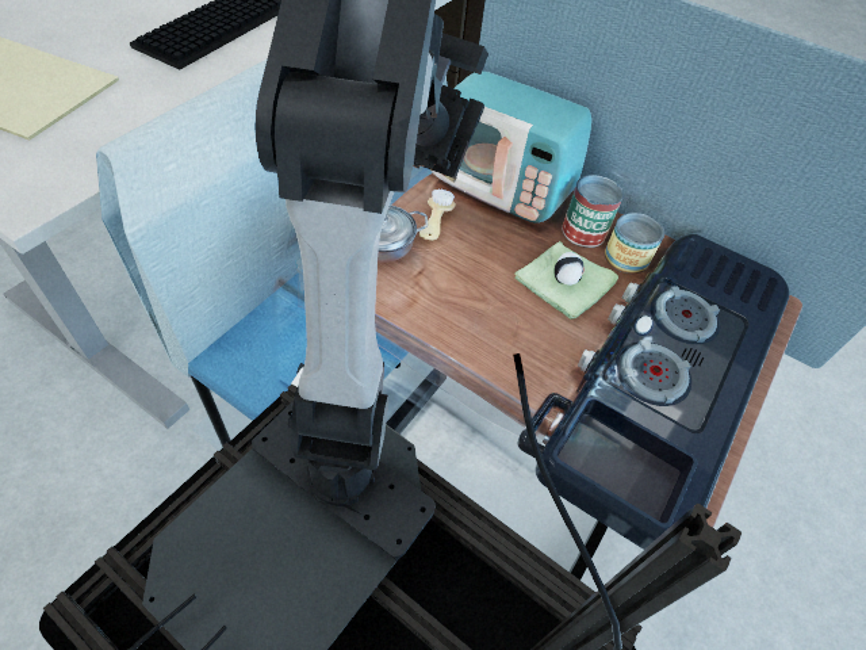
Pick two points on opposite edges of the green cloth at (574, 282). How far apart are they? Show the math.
True size ≈ 10.5 cm
Endpoints: (539, 257), (598, 300)
Size in pixels = √((598 - 539)² + (300 - 257)²) = 73 px
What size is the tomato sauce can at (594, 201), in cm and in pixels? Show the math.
True size ≈ 10.4 cm
Endpoints: (576, 245), (605, 177)
Size in pixels = √((605 - 576)² + (245 - 177)²) = 74 px
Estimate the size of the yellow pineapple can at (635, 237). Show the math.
True size ≈ 8.9 cm
Endpoints: (619, 270), (647, 215)
Size in pixels = √((647 - 619)² + (270 - 215)²) = 62 px
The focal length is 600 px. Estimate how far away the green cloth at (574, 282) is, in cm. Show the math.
Distance = focal length · true size / size in pixels = 600 · 10.5 / 73 = 86.3 cm
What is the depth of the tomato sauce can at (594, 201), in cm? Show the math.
Distance = focal length · true size / size in pixels = 600 · 10.4 / 74 = 84.3 cm
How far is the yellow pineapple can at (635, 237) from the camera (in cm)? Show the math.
Distance = focal length · true size / size in pixels = 600 · 8.9 / 62 = 86.1 cm
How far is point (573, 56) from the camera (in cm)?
83.6
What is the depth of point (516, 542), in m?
0.632
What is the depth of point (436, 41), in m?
0.649
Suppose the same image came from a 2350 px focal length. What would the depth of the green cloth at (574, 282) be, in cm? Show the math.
Distance = focal length · true size / size in pixels = 2350 · 10.5 / 73 = 338.0 cm
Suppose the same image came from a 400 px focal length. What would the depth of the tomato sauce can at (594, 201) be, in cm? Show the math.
Distance = focal length · true size / size in pixels = 400 · 10.4 / 74 = 56.2 cm
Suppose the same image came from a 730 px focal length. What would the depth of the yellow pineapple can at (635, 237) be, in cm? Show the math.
Distance = focal length · true size / size in pixels = 730 · 8.9 / 62 = 104.8 cm
